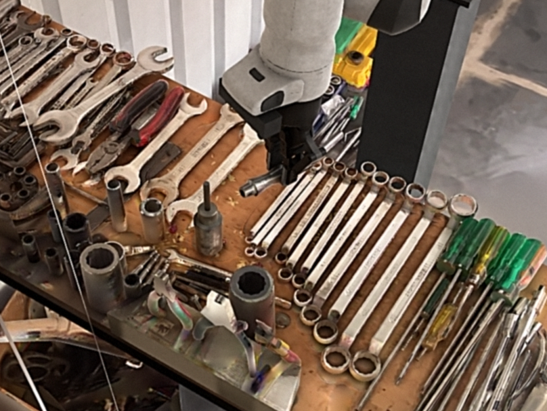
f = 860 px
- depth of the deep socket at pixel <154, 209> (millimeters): 1141
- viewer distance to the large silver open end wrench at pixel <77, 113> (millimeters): 1276
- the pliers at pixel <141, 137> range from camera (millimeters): 1253
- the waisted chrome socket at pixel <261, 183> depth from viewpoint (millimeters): 1152
